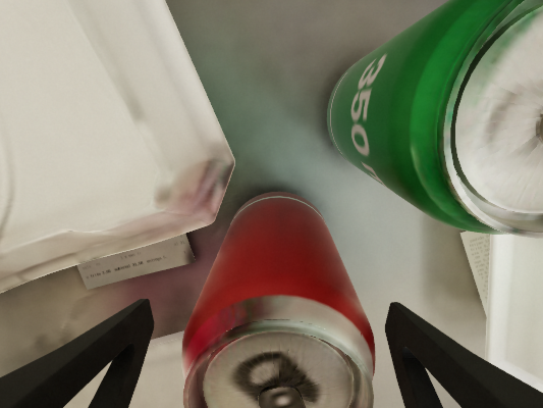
I want to know how far the spot at pixel x=430, y=228 is from the camera. [m] Digits only.
=> 0.195
I want to know how far the spot at pixel x=64, y=319 is from the camera. [m] Digits only.
=> 0.224
I want to know how far the spot at pixel x=76, y=6 is from the camera. [m] Digits only.
=> 0.089
I want to know how far the spot at pixel x=308, y=221 is from the camera. [m] Digits only.
=> 0.138
I want to know how far the spot at pixel x=460, y=152 is from the camera. [m] Digits only.
=> 0.063
